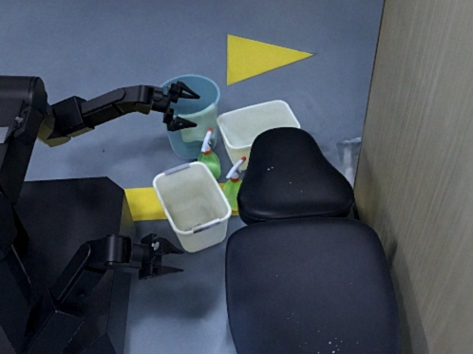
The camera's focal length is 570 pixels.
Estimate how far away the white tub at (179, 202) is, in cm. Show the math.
Physical span ≈ 29.4 cm
Edge pixels: (176, 167), (214, 243)
Span in pixels = √((214 - 176)² + (243 - 167)²) = 85 px
Depth = focal length · physical span / span in pixels = 570 · 29.4 / 85 = 197.2 cm
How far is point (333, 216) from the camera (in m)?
1.45
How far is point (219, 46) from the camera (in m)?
2.68
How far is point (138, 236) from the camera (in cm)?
196.4
